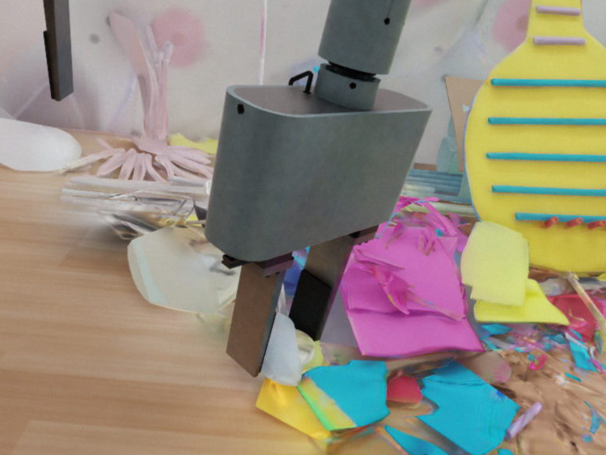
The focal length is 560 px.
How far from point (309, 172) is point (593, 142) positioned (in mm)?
395

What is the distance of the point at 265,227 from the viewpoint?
0.289 m

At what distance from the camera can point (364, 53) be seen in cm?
29.2

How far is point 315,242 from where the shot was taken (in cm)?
33.2

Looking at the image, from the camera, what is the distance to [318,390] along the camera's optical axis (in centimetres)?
36.6

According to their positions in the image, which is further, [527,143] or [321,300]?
[527,143]

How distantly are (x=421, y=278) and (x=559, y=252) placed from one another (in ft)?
0.565

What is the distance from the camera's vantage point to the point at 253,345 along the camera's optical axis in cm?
36.2

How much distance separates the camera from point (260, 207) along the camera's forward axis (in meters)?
0.282

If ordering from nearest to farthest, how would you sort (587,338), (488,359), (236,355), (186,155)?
(236,355) → (488,359) → (587,338) → (186,155)

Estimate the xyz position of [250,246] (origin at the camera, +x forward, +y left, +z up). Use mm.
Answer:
(293, 28, -10)

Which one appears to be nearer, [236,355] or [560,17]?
[236,355]

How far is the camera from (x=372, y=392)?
0.369 meters

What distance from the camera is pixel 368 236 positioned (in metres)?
0.387

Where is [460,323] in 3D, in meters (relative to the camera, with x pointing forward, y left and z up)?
(0.428, -0.121, -0.074)

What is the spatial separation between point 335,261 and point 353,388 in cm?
8.5
